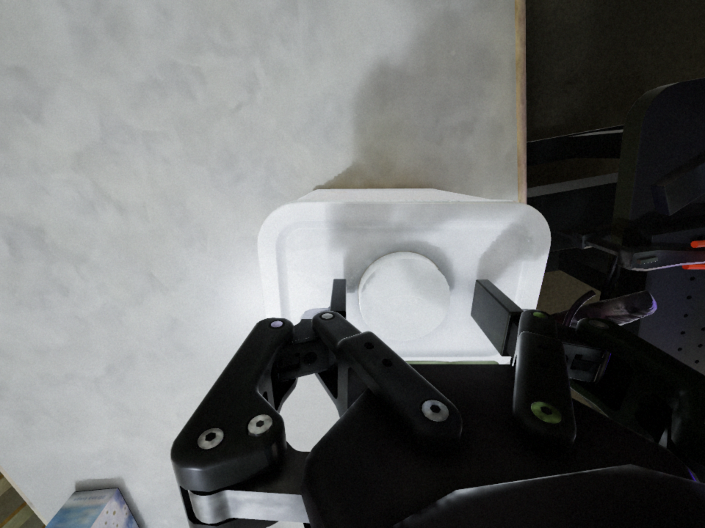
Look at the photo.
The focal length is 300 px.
Given the spot at (527, 350) and the spot at (537, 447), the farther one from the lens is the spot at (527, 350).
The estimated depth of the spot at (487, 215) from the camera is 0.16 meters.
In camera coordinates, the spot at (345, 184) has a depth of 0.31 meters.
In this image, the depth of the spot at (66, 376) is roughly 0.38 meters.
The distance between the lens and the spot at (229, 371) is 0.09 meters.
In the real scene, the spot at (414, 435) and the spot at (229, 371) are separated by 0.05 meters, point to point.
Seen from the camera, the spot at (414, 435) lies at a depth of 0.07 meters.
